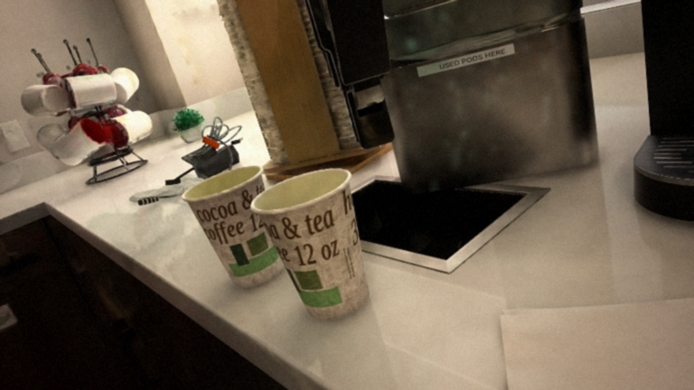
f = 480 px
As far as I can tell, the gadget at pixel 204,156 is 1070 mm from the camera.
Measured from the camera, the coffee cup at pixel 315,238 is 381 mm away.
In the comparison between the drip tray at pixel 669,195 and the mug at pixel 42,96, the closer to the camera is the drip tray.
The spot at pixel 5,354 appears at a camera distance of 1406 mm.
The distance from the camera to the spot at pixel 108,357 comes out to 1586 mm.
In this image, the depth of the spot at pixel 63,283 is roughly 1485 mm.
